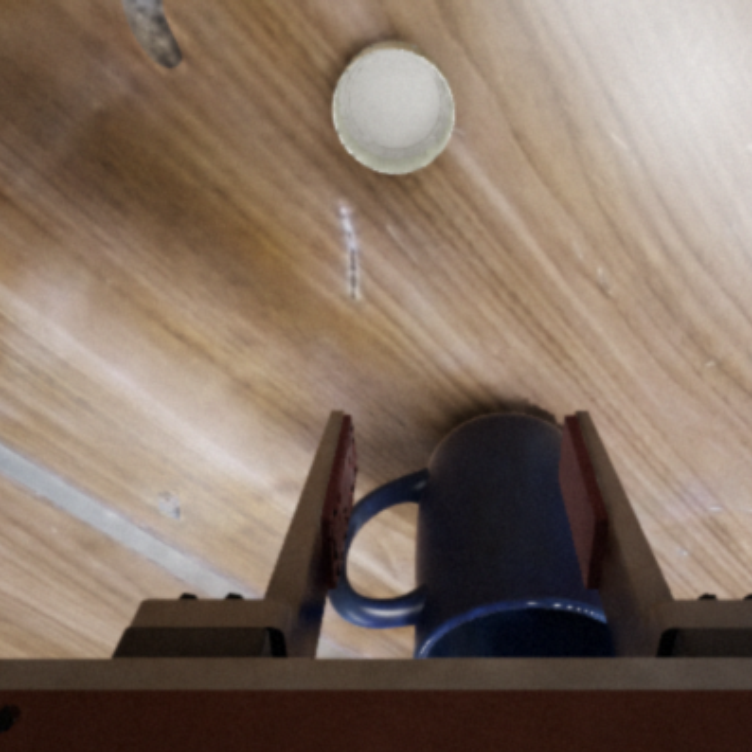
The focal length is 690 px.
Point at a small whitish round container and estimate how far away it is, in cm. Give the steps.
Location: (408, 101)
Edge pixels: (331, 107), (454, 107)
Apparent size = 454 - 331 = 123 px
Physical size: about 4.0 cm
Distance = focal length * physical size / apparent size = 690 * 4.0 / 123 = 22.4 cm
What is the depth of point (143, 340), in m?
0.287
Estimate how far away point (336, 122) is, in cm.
22.1
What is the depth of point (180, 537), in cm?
36.1
